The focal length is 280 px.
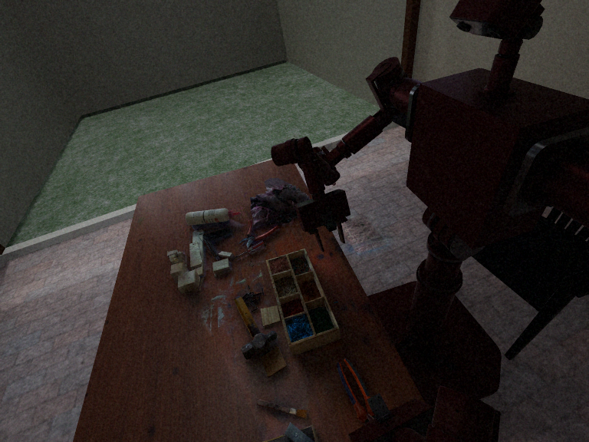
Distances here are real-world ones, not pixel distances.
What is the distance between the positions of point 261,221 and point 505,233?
2.743 ft

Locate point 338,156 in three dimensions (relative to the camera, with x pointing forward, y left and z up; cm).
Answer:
(102.1, -15.9, 23.1)

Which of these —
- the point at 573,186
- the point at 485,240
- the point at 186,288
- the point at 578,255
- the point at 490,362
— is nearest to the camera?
the point at 573,186

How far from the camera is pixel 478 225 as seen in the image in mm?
621

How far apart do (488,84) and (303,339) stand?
2.352 feet

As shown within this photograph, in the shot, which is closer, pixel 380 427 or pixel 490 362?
pixel 380 427

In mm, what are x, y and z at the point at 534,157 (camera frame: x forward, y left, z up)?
(459, -389, 102)

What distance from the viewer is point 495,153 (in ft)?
1.722

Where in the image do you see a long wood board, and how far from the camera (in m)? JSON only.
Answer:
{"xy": [198, 235], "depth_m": 1.202}

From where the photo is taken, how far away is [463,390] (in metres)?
1.123

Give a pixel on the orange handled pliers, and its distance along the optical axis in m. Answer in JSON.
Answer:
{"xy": [362, 412], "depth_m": 0.644}

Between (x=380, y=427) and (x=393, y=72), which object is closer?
(x=380, y=427)

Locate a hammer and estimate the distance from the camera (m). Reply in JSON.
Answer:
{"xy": [251, 349], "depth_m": 0.783}

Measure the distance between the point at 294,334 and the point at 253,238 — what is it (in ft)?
1.514

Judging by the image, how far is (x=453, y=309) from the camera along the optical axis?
1371mm

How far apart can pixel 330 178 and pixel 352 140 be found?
5.82 inches

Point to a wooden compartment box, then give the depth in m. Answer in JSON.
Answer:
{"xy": [304, 344], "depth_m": 0.760}

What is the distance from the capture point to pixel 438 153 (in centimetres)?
68.2

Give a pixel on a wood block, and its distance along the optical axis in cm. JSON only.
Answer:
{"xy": [189, 285], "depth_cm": 100.0}

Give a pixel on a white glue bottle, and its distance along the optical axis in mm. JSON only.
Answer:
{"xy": [212, 217], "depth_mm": 1231}

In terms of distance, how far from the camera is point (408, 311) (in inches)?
55.10

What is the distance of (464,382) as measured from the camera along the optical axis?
3.750 ft

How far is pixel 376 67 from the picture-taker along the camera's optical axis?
2.935 feet
